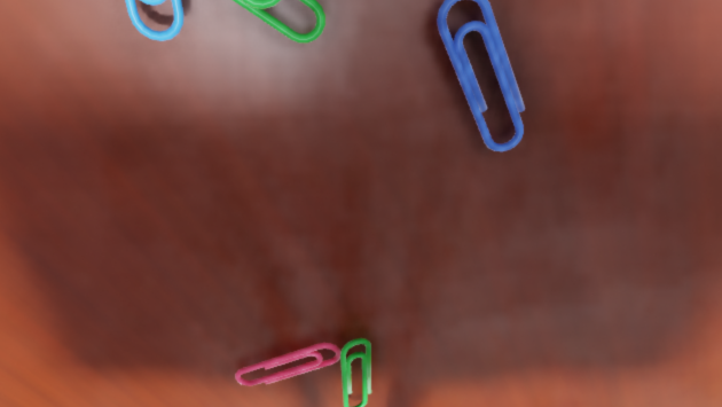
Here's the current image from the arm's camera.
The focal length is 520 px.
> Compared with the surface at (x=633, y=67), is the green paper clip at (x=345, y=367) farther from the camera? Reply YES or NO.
YES
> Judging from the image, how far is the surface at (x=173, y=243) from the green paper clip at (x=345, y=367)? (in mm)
49
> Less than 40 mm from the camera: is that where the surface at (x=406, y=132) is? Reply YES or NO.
NO
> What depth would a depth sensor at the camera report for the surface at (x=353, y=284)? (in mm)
111
